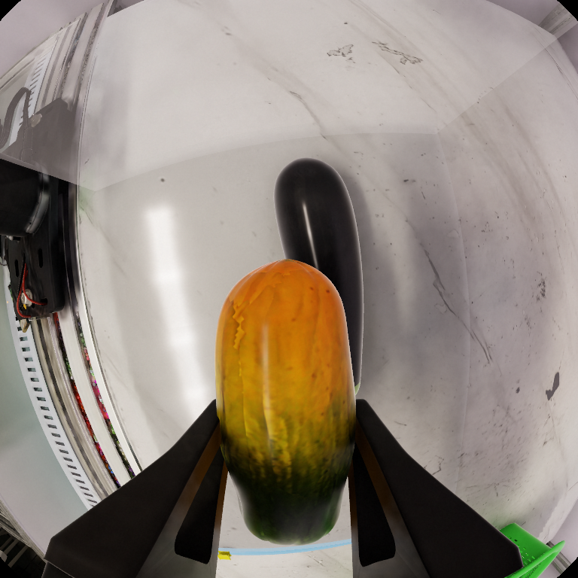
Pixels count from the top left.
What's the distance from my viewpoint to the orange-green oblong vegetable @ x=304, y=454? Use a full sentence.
From where the picture was taken, the orange-green oblong vegetable @ x=304, y=454 is about 0.066 m away.
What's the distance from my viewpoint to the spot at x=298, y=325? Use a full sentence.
From where the picture was taken, the spot at x=298, y=325 is about 0.068 m away.
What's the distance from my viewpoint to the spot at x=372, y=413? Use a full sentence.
From where the picture was taken, the spot at x=372, y=413 is about 0.081 m away.
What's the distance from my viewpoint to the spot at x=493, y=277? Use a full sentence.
From where the picture was taken, the spot at x=493, y=277 is about 0.175 m away.
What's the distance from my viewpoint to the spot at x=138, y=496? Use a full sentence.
From where the picture was taken, the spot at x=138, y=496 is about 0.041 m away.
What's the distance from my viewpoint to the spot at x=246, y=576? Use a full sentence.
From where the picture was taken, the spot at x=246, y=576 is about 0.200 m away.
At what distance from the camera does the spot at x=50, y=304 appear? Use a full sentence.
Measured from the camera, the spot at x=50, y=304 is 0.154 m away.
